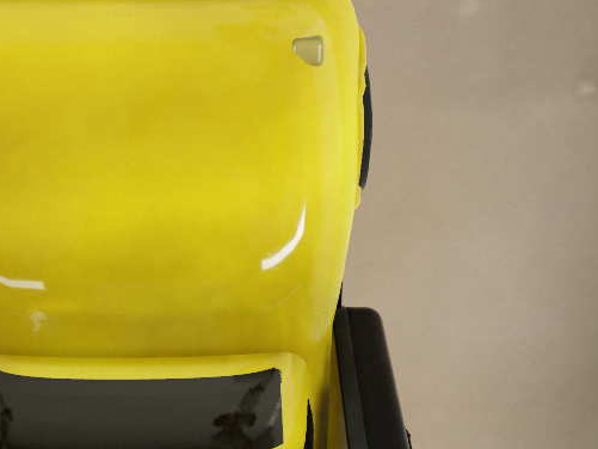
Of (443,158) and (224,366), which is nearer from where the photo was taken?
(224,366)

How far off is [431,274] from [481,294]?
18mm

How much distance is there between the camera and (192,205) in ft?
0.246

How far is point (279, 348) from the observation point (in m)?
0.082

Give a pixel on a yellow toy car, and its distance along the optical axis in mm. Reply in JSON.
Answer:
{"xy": [155, 118], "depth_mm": 72}

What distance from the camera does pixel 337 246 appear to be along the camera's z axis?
8.1 cm

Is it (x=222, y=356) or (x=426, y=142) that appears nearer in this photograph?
(x=222, y=356)

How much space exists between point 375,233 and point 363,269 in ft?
0.041

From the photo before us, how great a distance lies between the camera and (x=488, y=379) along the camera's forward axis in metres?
0.274

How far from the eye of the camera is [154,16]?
0.071m

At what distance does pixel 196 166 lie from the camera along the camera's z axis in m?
0.074

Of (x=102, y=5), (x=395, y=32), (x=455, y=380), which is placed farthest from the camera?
(x=455, y=380)

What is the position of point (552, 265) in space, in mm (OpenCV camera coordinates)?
(76, 12, 254)

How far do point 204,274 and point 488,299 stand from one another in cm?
19.5

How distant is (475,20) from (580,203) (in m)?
0.064

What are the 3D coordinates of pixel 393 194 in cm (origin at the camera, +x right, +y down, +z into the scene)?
(2.7, -0.9, 24.2)

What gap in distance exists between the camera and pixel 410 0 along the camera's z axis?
0.216 m

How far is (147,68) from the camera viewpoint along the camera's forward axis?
7.2 centimetres
